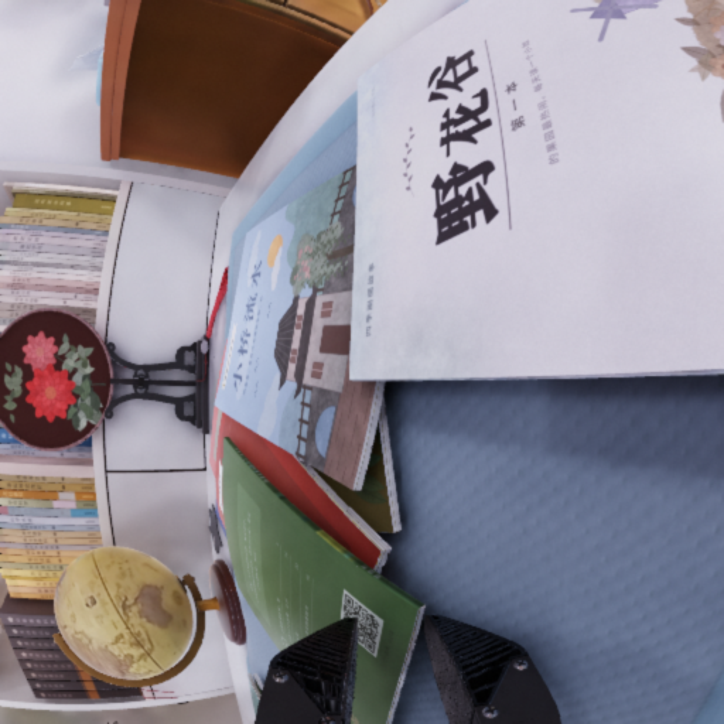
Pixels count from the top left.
how far away is the round floral fan at pixel (64, 371) from the camera in this shot
~42.3cm

depth from camera for pixel (320, 338)
~19.7cm

If I'm looking through this camera, how far away is the yellow globe at pixel (99, 627)?
~28.0cm

Which sits further from the lens, the shelf book at pixel (4, 549) or pixel (447, 389)?
the shelf book at pixel (4, 549)

